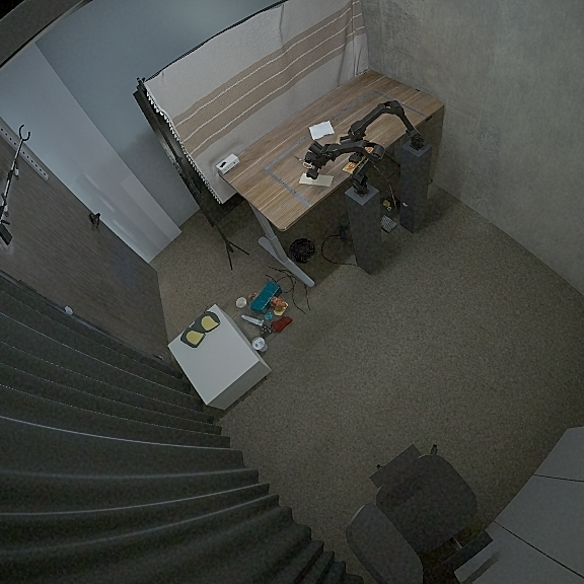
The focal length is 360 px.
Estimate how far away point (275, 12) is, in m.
1.646
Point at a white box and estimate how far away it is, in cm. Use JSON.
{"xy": [226, 372], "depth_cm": 226.3}
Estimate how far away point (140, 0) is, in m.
1.579
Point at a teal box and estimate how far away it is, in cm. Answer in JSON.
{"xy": [272, 289], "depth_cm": 269.7}
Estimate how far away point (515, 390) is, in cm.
220.7
